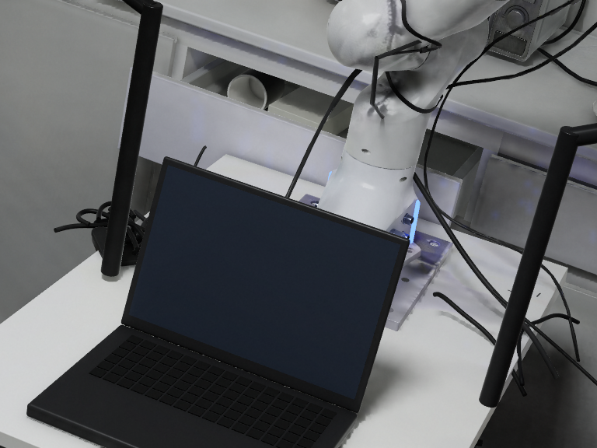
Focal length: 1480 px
- camera to the laptop seen at column 235, row 289 distance pls
(in m) Format: JSON
- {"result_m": 1.84}
- Is the spot at column 54, row 64 or is the spot at column 417, row 397 the farther one from the camera? Format: JSON
- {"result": "spot at column 54, row 64"}
- What distance is the spot at column 145, row 173 from the camera at, in m? Format: JSON
- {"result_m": 2.78}
- Let me check the distance from the spot at column 443, row 142 to the laptop seen at column 235, row 289. (in m) Format: JSON
- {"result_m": 1.08}
